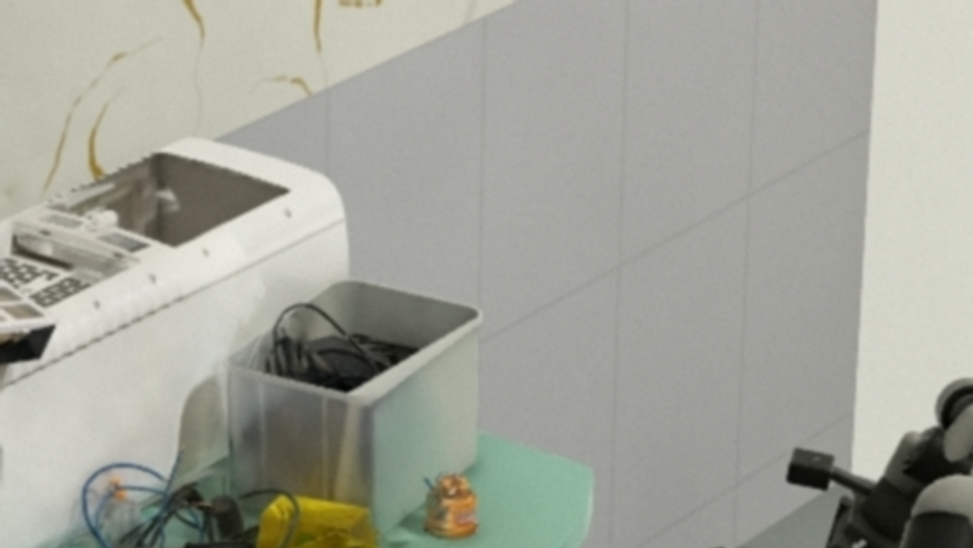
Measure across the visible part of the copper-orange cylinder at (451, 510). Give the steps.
Real size: about 6.8 cm
Opposite edges: (451, 475), (451, 538)
Size in pixels = 538 - 475 = 63 px
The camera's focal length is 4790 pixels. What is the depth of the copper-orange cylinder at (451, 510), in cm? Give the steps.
Depth = focal length * real size / size in pixels = 4790 * 6.8 / 63 = 517.0 cm
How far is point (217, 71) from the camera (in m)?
5.462
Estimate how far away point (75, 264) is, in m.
5.225
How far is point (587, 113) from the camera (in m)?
6.163
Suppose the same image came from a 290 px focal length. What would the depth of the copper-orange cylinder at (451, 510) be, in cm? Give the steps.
Depth = focal length * real size / size in pixels = 290 * 6.8 / 63 = 31.3 cm
